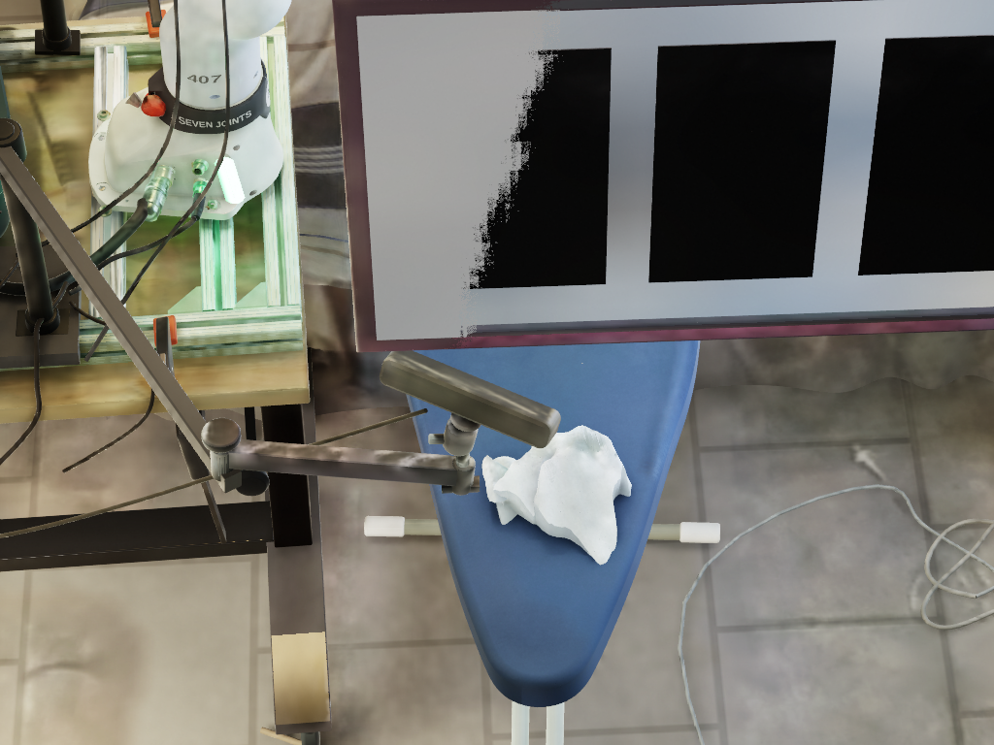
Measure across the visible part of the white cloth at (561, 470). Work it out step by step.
Physical span ≈ 11.5 cm
Opposite edges: (539, 527), (581, 424)
Span in pixels = √((581 - 539)² + (527 - 424)²) = 111 px
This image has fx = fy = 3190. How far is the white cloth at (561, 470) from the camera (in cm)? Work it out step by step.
Distance = focal length × physical span / span in pixels = 3190 × 11.5 / 111 = 330.5 cm
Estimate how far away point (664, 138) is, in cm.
258.6
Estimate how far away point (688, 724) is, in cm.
421.0
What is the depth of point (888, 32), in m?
2.504
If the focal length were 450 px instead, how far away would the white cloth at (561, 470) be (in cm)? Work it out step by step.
Distance = focal length × physical span / span in pixels = 450 × 11.5 / 111 = 46.6 cm
